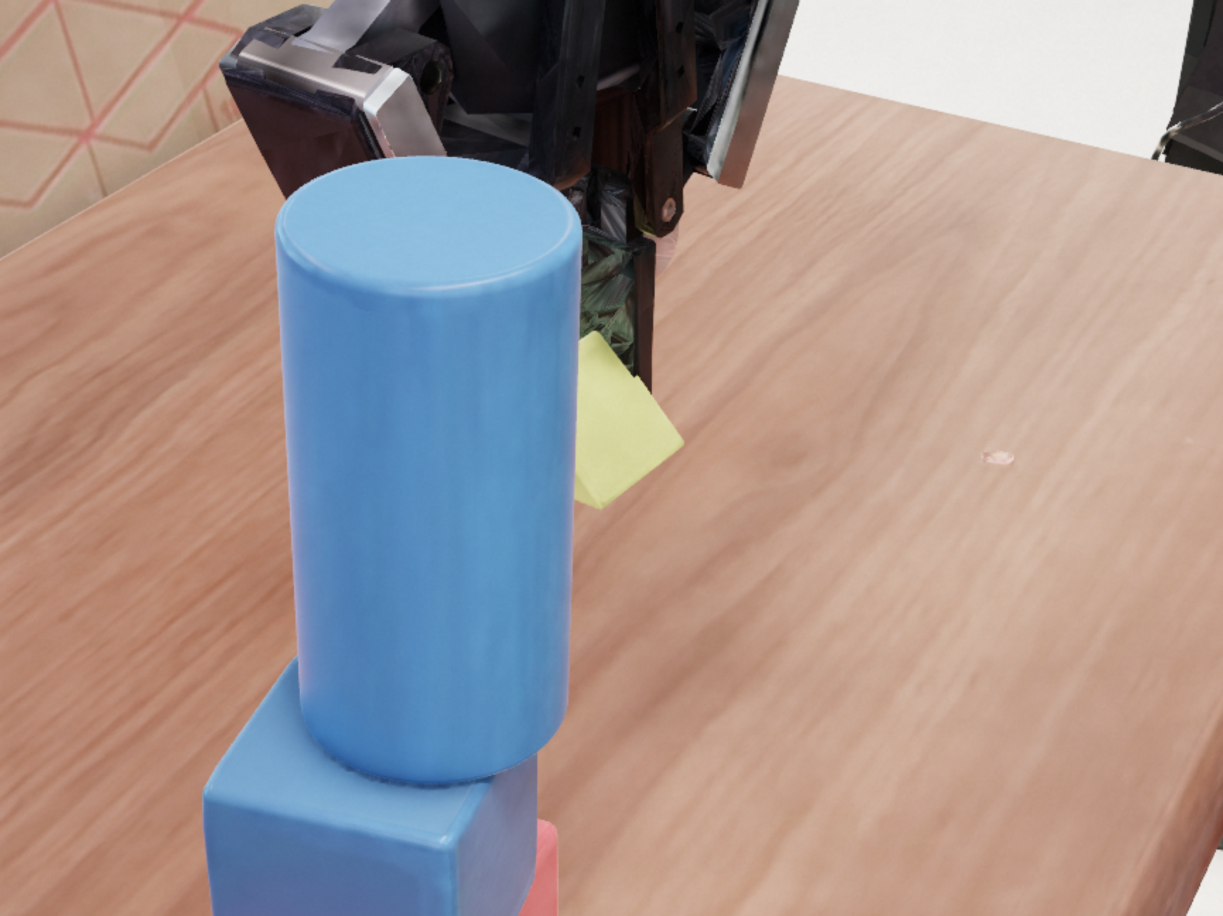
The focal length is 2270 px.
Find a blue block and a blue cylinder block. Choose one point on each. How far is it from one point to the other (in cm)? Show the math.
Blue block: at (306, 872), depth ≈ 24.5 cm
Blue cylinder block: at (417, 468), depth ≈ 22.1 cm
Difference in the image plane ≈ 4.5 cm
Depth difference = 24.5 - 22.1 = 2.4 cm
Total distance = √(difference in the image plane² + depth difference²) = √(4.5² + 2.4²) = 5.1 cm
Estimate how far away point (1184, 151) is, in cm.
161.0
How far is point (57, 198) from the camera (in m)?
0.639
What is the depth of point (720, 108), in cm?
43.1
